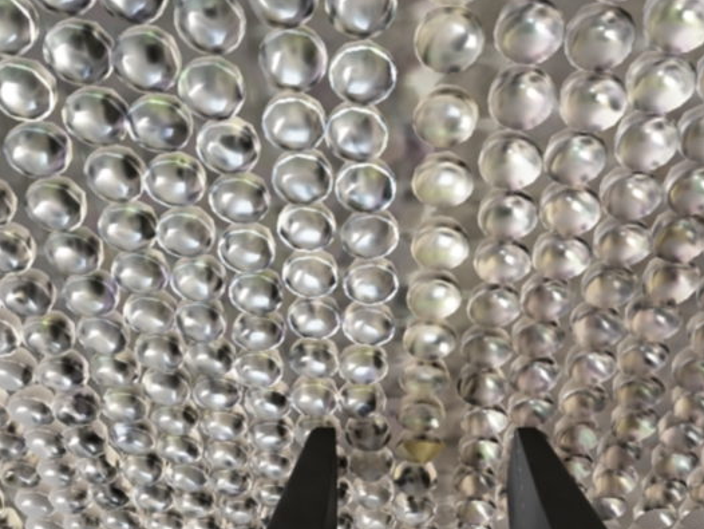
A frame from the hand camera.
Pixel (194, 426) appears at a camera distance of 0.116m.
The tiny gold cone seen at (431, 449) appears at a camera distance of 0.116m.
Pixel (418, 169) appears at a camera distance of 0.086m.
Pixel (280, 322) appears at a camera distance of 0.103m.
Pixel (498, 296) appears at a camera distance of 0.101m.
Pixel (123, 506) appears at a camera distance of 0.129m.
